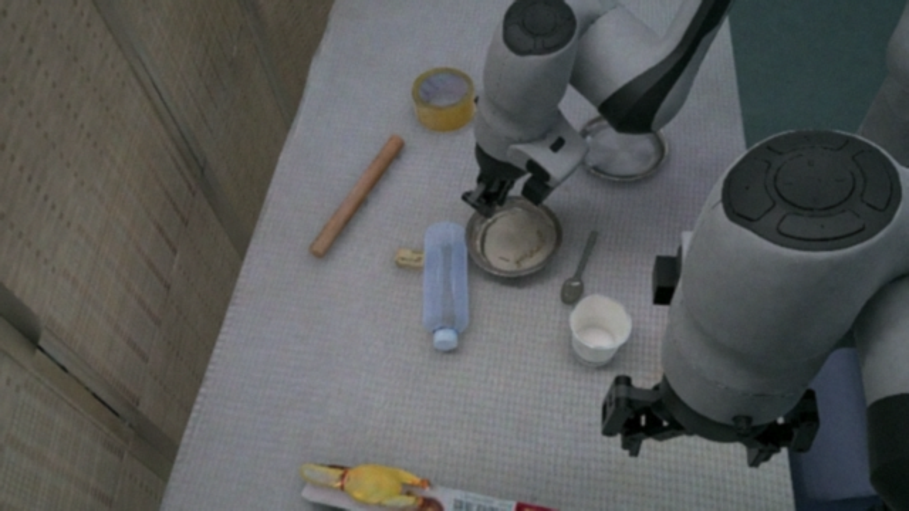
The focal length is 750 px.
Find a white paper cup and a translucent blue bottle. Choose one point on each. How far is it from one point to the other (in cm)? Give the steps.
White paper cup: at (591, 325), depth ≈ 98.7 cm
Translucent blue bottle: at (446, 314), depth ≈ 96.2 cm
Gap across the image ≈ 19.0 cm
Depth gap = 98.7 − 96.2 = 2.5 cm
Straight-line distance = √(gap across the image² + depth gap²) = √(19.0² + 2.5²) = 19.2 cm
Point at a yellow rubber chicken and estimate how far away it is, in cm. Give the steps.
Pixel: (381, 486)
Edge pixels: (362, 503), (366, 464)
Size in pixels = √((366 − 362)² + (503 − 464)²) = 39 px
Actual size ≈ 4.2 cm
Distance from the camera = focal length × actual size / size in pixels = 750 × 4.2 / 39 = 80.8 cm
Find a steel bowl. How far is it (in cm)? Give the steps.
Pixel: (551, 224)
Edge pixels: (472, 258), (556, 216)
Size in pixels = √((556 − 472)² + (258 − 216)²) = 94 px
Actual size ≈ 13.5 cm
Distance from the camera = focal length × actual size / size in pixels = 750 × 13.5 / 94 = 107.7 cm
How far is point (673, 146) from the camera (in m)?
1.16
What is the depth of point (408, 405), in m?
0.96
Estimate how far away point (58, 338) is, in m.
0.86
